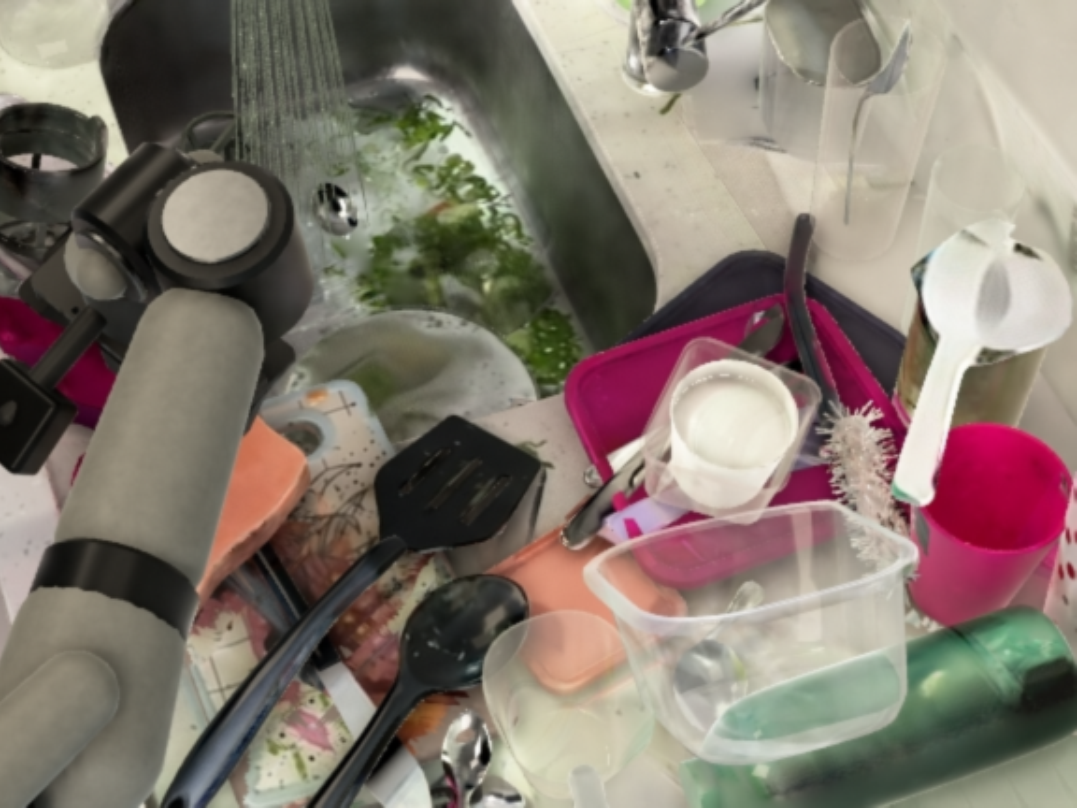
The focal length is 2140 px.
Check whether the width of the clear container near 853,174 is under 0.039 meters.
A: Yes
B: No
B: No
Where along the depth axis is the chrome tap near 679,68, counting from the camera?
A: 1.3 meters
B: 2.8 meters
A: 1.3 meters
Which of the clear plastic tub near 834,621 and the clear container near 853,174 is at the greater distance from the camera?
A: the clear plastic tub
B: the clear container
B: the clear container
